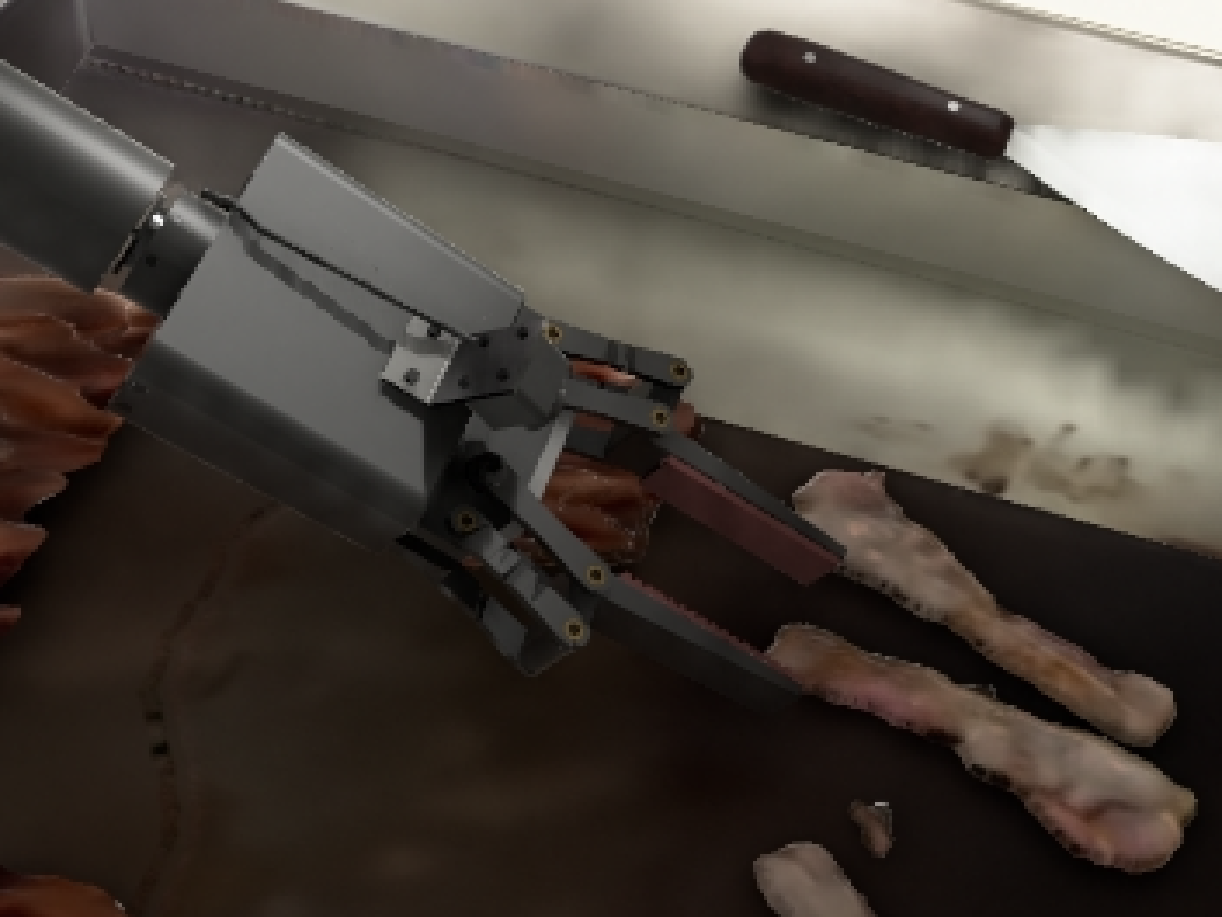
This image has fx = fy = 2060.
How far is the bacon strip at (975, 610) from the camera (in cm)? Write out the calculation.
Actual size ≈ 14.8 cm
Edge pixels: (806, 482), (1150, 743)
Apparent size = √((1150 − 806)² + (743 − 482)²) = 432 px
Distance = focal length × actual size / apparent size = 2060 × 14.8 / 432 = 70.6 cm
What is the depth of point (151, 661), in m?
0.69
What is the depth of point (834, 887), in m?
0.65
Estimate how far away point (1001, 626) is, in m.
0.71
